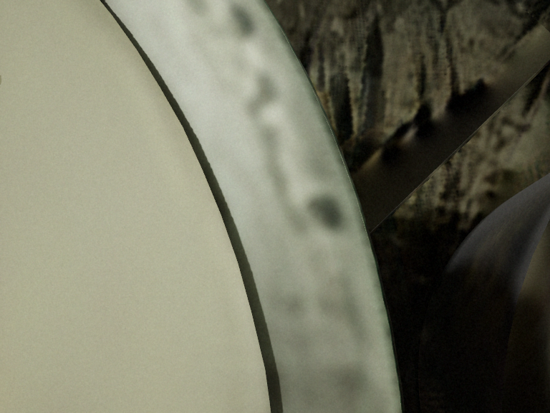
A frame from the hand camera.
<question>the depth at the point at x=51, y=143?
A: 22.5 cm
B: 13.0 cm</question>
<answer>B</answer>
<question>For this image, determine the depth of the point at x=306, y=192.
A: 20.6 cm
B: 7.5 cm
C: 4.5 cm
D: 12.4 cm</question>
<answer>D</answer>
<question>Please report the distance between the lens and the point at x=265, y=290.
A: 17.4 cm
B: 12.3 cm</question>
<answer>B</answer>
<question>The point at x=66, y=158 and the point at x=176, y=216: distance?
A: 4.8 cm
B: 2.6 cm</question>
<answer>B</answer>
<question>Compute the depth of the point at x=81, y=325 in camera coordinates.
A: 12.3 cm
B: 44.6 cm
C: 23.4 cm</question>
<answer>A</answer>
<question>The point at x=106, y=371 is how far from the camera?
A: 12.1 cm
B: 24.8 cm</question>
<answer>A</answer>
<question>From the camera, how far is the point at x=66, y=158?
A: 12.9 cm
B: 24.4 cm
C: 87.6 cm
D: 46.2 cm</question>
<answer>A</answer>
